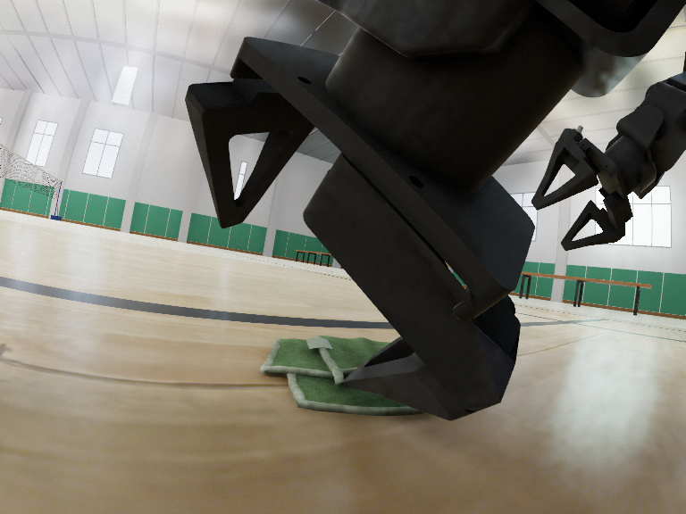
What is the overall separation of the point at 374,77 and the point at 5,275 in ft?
1.134

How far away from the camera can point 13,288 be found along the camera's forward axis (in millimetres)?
154

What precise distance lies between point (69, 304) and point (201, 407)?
16.4 centimetres

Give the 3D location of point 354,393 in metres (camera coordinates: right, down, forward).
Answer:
(0.005, 0.065, 0.142)

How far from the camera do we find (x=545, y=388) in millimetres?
173

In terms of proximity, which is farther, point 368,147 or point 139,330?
point 139,330

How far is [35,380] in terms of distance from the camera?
0.235ft

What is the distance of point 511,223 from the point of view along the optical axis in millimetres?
85

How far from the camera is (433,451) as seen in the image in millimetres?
96

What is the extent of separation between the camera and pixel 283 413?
0.113 m

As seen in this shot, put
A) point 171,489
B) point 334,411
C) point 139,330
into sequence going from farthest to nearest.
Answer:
1. point 139,330
2. point 334,411
3. point 171,489

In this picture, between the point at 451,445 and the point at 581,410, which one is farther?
the point at 581,410

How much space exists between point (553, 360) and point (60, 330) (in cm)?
39.9

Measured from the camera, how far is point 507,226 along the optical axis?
0.267 feet

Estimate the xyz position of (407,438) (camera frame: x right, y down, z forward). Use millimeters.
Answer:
(25, 69, 106)

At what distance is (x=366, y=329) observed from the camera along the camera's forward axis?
0.328 meters

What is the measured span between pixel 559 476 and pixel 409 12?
139 millimetres

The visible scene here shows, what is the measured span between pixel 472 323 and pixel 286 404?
0.295ft

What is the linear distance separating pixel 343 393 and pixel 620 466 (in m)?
0.129

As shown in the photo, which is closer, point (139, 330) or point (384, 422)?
point (384, 422)

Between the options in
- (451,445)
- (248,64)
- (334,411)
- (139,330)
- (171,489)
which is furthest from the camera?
(139,330)

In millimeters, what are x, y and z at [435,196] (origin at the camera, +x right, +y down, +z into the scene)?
(20, -13, 65)

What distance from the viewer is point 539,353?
0.290 metres
